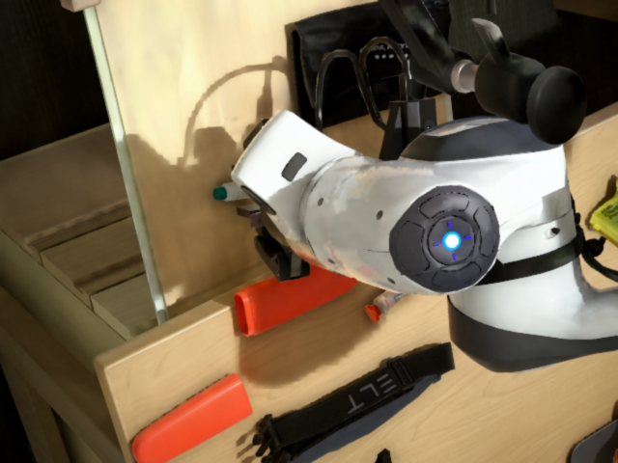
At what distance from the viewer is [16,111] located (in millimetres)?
1704

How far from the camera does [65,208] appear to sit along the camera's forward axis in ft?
4.803

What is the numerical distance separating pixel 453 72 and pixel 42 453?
1.087 meters

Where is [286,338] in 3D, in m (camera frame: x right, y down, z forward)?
(-0.020, 0.095, 1.097)

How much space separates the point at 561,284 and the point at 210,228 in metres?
0.368

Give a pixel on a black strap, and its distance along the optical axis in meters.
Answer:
[307,434], 1.116 meters

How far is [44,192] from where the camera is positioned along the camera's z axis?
4.984 feet

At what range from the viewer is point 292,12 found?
1.085m

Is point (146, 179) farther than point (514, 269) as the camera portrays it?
Yes

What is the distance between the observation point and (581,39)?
2.246 meters

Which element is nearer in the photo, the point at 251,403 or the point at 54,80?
the point at 251,403

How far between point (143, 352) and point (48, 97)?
79.3 centimetres

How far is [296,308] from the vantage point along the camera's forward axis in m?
1.071

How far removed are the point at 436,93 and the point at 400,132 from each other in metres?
0.259

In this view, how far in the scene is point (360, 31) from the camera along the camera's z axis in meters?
1.101

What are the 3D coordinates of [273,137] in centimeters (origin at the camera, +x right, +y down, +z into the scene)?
(-2.5, -6.7, 88.4)

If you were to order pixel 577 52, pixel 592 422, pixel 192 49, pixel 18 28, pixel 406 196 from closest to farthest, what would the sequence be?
pixel 406 196 < pixel 192 49 < pixel 592 422 < pixel 18 28 < pixel 577 52

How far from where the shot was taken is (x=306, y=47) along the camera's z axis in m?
1.075
